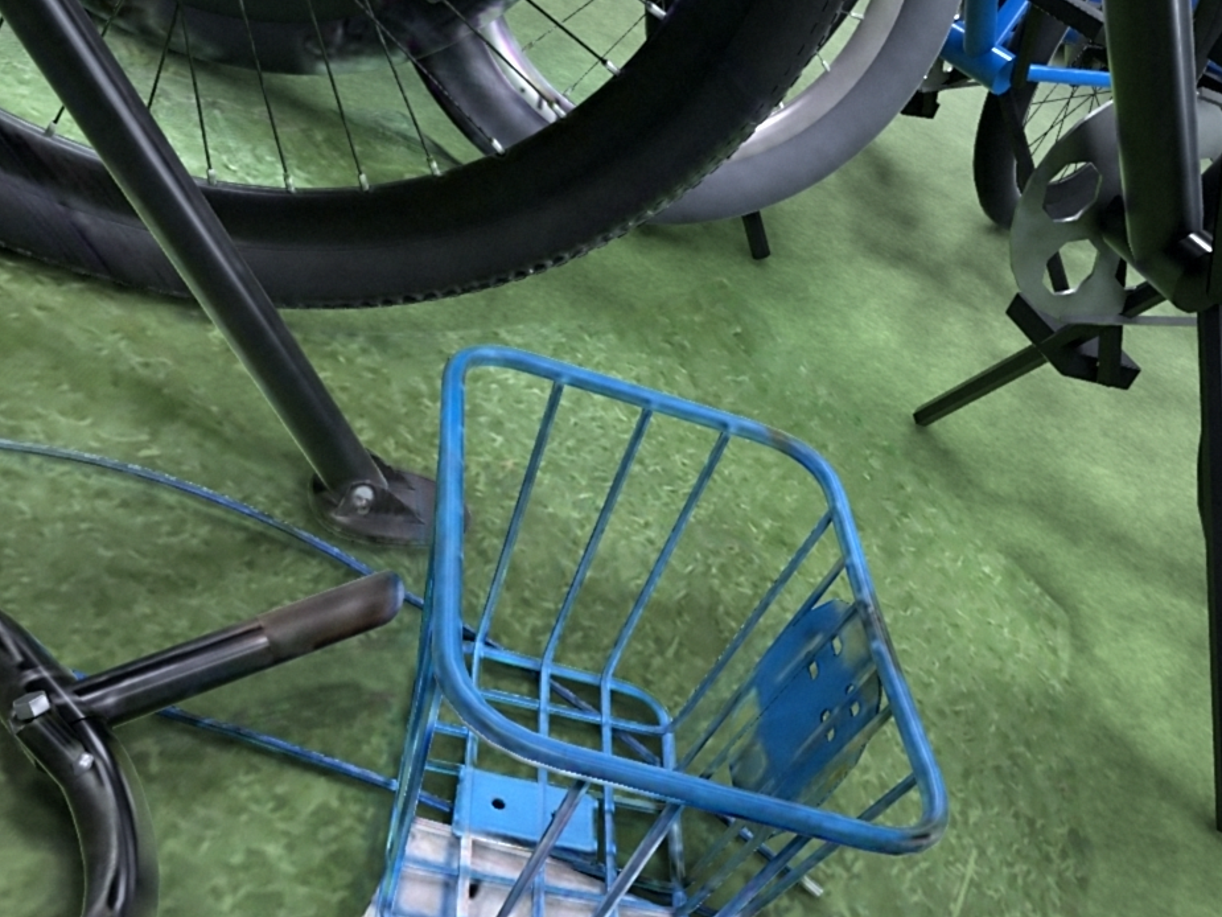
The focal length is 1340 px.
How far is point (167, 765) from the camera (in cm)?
54.3
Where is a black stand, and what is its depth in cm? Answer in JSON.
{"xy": [68, 46], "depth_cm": 52.1}
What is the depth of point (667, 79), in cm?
73.3
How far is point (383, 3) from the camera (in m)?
1.021
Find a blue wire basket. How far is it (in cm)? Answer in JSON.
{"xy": [760, 751], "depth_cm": 59.1}
